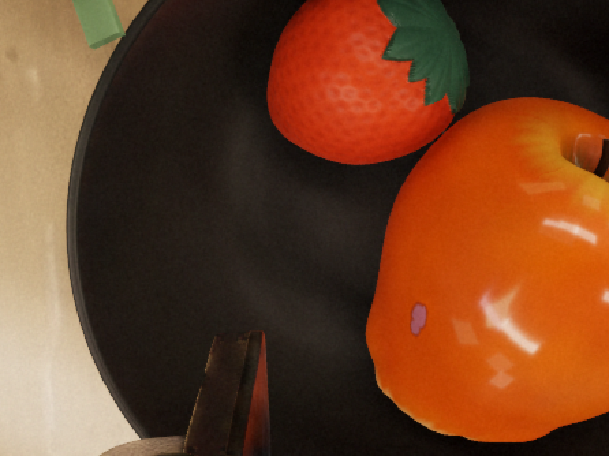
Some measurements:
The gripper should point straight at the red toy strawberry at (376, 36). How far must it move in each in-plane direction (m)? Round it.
0.02 metres left, 0.04 metres up
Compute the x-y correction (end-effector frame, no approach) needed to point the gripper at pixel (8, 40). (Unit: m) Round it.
0.12 metres left, 0.04 metres up
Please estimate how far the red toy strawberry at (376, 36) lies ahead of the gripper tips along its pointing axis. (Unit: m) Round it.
0.07 metres
